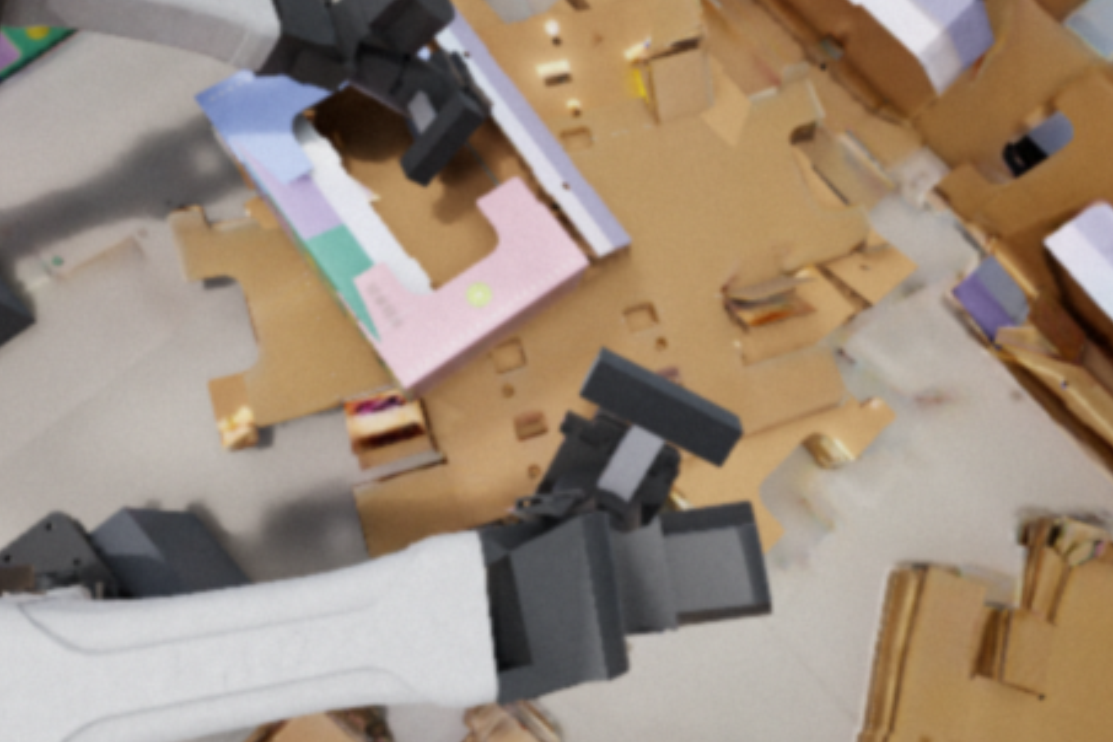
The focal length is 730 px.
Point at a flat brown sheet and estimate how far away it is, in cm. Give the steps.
Position in the image: (590, 72)
Opposite edges: (586, 10), (609, 103)
Size in pixels = √((609 - 586)² + (103 - 10)²) = 96 px
Physical size ≈ 12.9 cm
Depth = focal length × physical size / size in pixels = 730 × 12.9 / 96 = 98.1 cm
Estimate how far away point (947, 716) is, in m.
0.857
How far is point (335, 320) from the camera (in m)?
0.865
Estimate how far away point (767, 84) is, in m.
1.059
